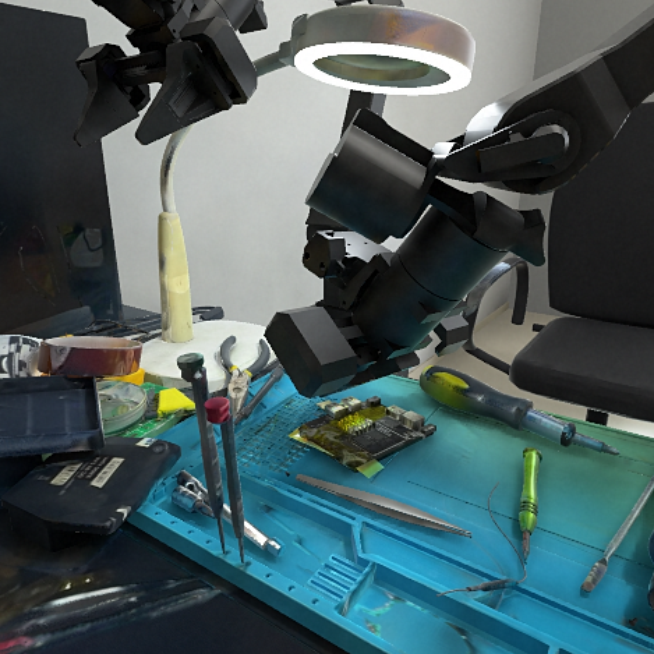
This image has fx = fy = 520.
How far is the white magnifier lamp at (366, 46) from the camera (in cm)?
36.2
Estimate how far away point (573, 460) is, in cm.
39.1
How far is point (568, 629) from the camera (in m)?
0.26
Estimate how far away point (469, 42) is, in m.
0.35
